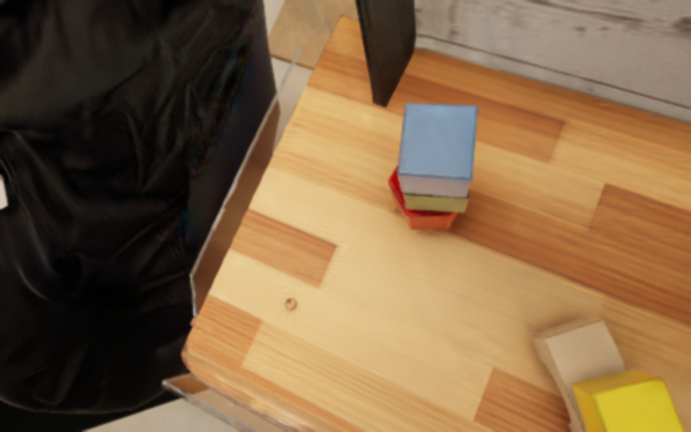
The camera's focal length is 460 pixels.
**Question:** The blue box seen at (446, 150) and the red block seen at (412, 216): which one is nearer to the camera?
**Answer:** That's the blue box.

**Question:** Is the wooden block seen at (566, 357) less than 10 cm out from the lens? Return a boolean.
**Answer:** False

**Question:** Can you tell how far the point at (547, 411) is from the camera (cm)?
**Answer:** About 24.0 cm from the camera.

**Question:** Between the wooden block seen at (566, 357) and the blue box seen at (446, 150), what's the distance (cm)?
**Answer:** My estimate is 12.0 cm.

**Question:** For this image, is the point at (591, 172) less than 50 cm away from the camera? Return a boolean.
**Answer:** True

**Question:** Judging from the image, how far is the red block seen at (412, 216) from the point at (88, 319) (cm)?
**Answer:** The distance is about 28.1 cm.

